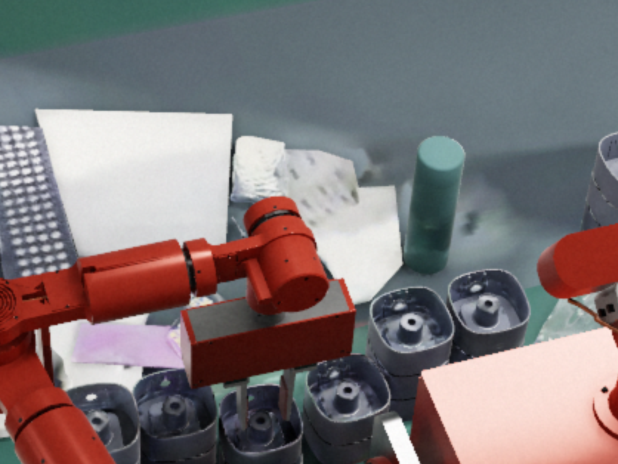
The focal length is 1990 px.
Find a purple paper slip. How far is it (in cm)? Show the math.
Position in the image: (98, 339)
Edge pixels: (75, 344), (168, 346)
Size in the image = √((168 − 75)² + (346 − 344)²) = 93 px
True size ≈ 10.1 cm
Depth = focal length × true size / size in the image = 1990 × 10.1 / 93 = 216.1 cm
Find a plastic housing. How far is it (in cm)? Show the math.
Position in the image: (414, 343)
Edge pixels: (411, 286), (411, 374)
Size in the image = 374 − 286 = 88 px
True size ≈ 9.7 cm
Depth = focal length × true size / size in the image = 1990 × 9.7 / 88 = 219.4 cm
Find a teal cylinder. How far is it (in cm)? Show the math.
Position in the image: (423, 225)
Edge pixels: (409, 201), (456, 208)
Size in the image = √((456 − 409)² + (208 − 201)²) = 48 px
True size ≈ 5.3 cm
Depth = focal length × true size / size in the image = 1990 × 5.3 / 48 = 219.7 cm
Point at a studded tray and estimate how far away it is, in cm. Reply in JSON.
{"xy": [49, 248], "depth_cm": 226.9}
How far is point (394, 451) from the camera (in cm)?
155.0
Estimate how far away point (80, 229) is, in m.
2.293
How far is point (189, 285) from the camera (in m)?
1.741
